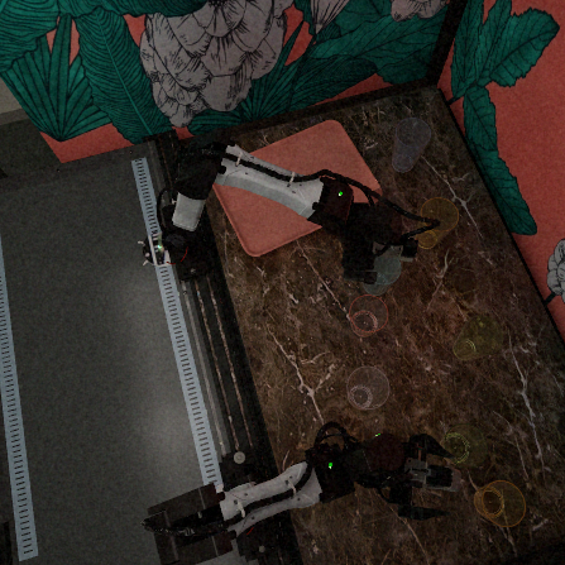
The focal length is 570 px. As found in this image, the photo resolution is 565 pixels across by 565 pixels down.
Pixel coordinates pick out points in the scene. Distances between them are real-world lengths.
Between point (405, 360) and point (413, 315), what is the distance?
10.9cm

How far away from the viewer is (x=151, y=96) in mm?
1353

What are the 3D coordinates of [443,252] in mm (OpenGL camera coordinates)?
(386, 74, -1376)

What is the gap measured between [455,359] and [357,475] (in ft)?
1.552

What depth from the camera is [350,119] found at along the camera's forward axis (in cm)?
150.2

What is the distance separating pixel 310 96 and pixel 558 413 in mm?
983

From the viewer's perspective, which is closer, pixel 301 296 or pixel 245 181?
pixel 245 181

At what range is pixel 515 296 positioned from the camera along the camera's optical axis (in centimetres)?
133.8

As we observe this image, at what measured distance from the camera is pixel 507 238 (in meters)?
1.386

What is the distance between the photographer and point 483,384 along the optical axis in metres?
1.274

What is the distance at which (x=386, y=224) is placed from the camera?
995 mm

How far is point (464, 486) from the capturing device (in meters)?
1.208

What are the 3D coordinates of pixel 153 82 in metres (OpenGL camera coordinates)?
(-0.300, 0.466, -1.311)

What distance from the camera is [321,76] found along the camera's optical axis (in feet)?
4.810

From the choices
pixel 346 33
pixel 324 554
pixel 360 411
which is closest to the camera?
pixel 324 554

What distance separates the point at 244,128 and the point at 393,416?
33.12 inches

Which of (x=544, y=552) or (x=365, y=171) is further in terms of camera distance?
(x=365, y=171)
